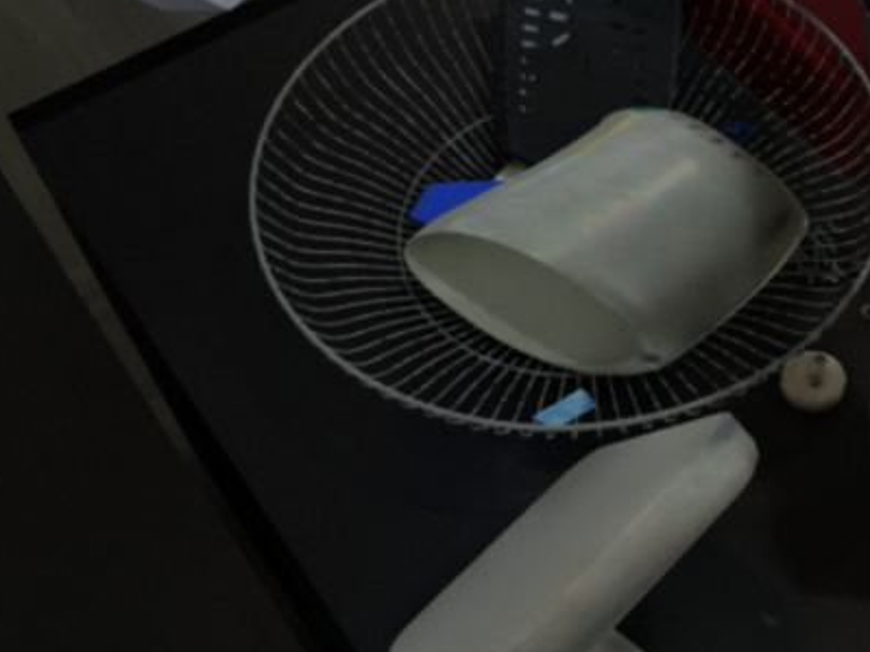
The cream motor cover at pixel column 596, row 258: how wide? Around 211 millimetres.
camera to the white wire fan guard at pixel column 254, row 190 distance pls Around 900 millimetres.
